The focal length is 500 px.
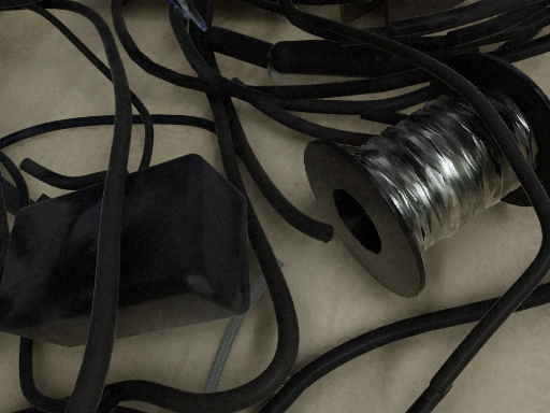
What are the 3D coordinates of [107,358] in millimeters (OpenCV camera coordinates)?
(-32, 29, 95)

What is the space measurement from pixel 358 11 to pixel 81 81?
0.507 ft

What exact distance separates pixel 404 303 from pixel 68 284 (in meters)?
0.102

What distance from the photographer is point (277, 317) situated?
5.58 inches

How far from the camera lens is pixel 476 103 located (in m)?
0.136

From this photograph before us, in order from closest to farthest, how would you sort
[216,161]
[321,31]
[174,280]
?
[174,280]
[321,31]
[216,161]

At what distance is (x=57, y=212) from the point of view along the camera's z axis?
157 millimetres

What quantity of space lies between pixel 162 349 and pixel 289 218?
61 millimetres

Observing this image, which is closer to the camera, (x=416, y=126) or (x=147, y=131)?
(x=416, y=126)

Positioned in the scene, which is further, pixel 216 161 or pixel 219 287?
pixel 216 161

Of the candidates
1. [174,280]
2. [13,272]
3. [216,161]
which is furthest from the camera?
[216,161]

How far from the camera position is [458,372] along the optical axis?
0.386 feet

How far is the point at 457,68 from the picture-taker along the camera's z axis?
0.155 meters

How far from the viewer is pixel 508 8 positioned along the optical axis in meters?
0.172

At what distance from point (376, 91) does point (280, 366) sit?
11.9cm

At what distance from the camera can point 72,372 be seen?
17.0 centimetres

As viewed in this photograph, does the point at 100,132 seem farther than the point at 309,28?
Yes

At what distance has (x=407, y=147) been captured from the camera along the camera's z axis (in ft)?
0.459

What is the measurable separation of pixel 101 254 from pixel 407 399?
0.305ft

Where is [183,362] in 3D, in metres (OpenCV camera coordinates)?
(-0.030, 0.051, 0.164)

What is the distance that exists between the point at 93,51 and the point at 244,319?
0.672 ft

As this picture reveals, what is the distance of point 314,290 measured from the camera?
0.170 m

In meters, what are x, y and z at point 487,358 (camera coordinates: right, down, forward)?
(0.061, 0.044, 0.145)
